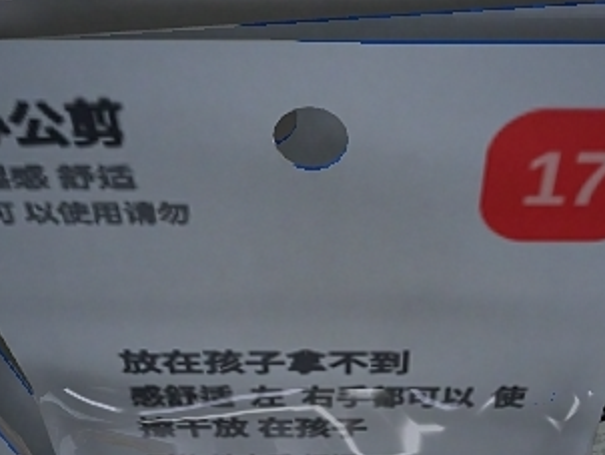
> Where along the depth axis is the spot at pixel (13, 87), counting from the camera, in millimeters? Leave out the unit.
89
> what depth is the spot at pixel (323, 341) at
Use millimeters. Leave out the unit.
111
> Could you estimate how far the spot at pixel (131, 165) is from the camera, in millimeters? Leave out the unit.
94
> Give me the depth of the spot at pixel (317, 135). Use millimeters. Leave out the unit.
100
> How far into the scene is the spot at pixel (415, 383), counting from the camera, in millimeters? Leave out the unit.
116
